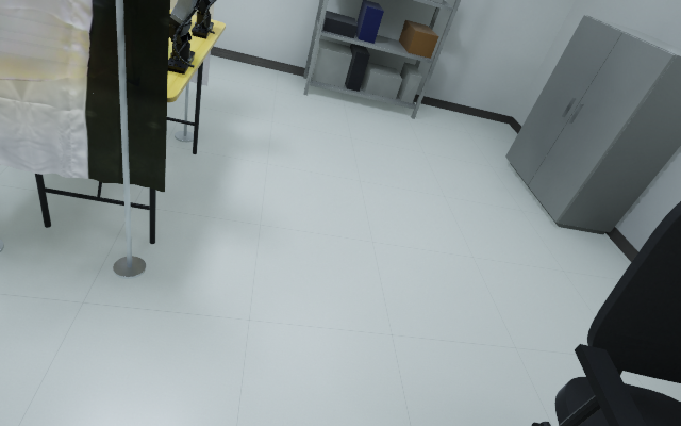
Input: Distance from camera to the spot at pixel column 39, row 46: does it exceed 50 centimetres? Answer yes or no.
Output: yes
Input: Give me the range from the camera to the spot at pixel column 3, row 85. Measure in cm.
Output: Its depth is about 129 centimetres.
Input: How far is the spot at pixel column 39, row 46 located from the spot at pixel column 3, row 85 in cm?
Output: About 18 centimetres, straight-line.
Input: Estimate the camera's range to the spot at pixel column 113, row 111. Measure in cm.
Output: Roughly 138 centimetres from the viewpoint.
